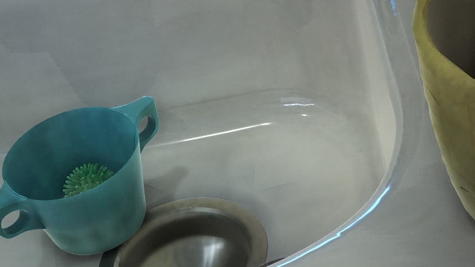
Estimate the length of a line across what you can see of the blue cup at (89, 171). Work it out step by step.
Real size ~ 9.8 cm
Endpoints: (4, 158), (143, 180)
Apparent size = sqrt((143 - 4)**2 + (180 - 158)**2) = 141 px
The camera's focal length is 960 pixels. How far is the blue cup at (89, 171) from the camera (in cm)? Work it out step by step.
Distance from the camera = focal length * real size / apparent size = 960 * 9.8 / 141 = 66.7 cm
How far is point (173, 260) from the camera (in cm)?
68.1
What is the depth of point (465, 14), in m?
0.317
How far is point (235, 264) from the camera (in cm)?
66.3
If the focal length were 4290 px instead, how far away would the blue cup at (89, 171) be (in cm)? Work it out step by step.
Distance from the camera = focal length * real size / apparent size = 4290 * 9.8 / 141 = 298.2 cm
